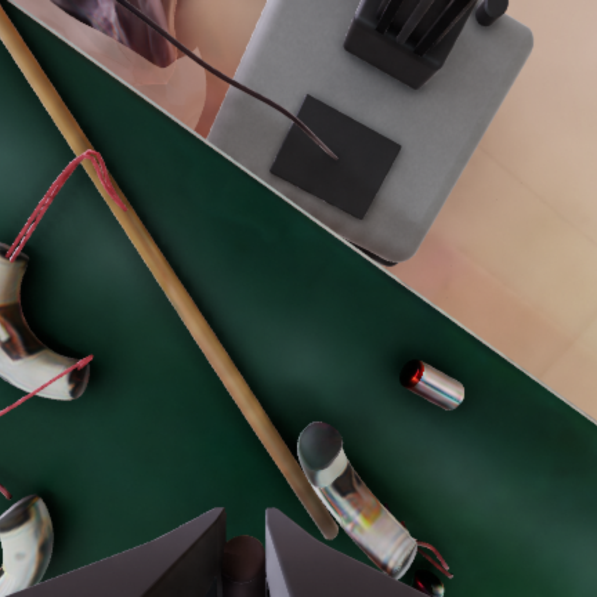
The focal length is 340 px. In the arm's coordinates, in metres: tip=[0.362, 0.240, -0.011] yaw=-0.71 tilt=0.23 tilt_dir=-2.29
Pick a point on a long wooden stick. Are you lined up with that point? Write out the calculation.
Long wooden stick: at (219, 357)
Going straight down, the gripper lands at: (252, 429)
Gap right in the picture ≈ -0.010 m
Gap up in the picture ≈ 0.031 m
Picture right, in the arm's axes = (cos(yaw), sin(yaw)) = (cos(-0.71), sin(-0.71)) = (0.758, -0.652)
Picture up, in the arm's axes = (-sin(yaw), cos(yaw)) = (0.652, 0.758)
Move = gap right · picture right + gap up · picture up = -0.010 · (0.758, -0.652) + 0.031 · (0.652, 0.758) = (0.013, 0.030) m
Goal = tip + move = (0.362, 0.240) + (0.013, 0.030) = (0.375, 0.270) m
Distance to move = √(0.013² + 0.030²) = 0.033 m
Lined up (within 0.02 m)? 0.033 ≥ 0.02, so no
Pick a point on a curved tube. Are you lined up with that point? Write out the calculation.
Curved tube: at (337, 494)
Going straight down, the gripper lands at: (252, 429)
Gap right in the picture ≈ 0.030 m
Gap up in the picture ≈ -0.016 m
Picture right, in the arm's axes = (cos(yaw), sin(yaw)) = (cos(-0.71), sin(-0.71)) = (0.758, -0.652)
Picture up, in the arm's axes = (-sin(yaw), cos(yaw)) = (0.652, 0.758)
Move = gap right · picture right + gap up · picture up = 0.030 · (0.758, -0.652) + (-0.016) · (0.652, 0.758) = (0.012, -0.032) m
Goal = tip + move = (0.362, 0.240) + (0.012, -0.032) = (0.374, 0.208) m
Distance to move = √(0.012² + (-0.032)²) = 0.034 m
Lined up (within 0.02 m)? 0.034 ≥ 0.02, so no
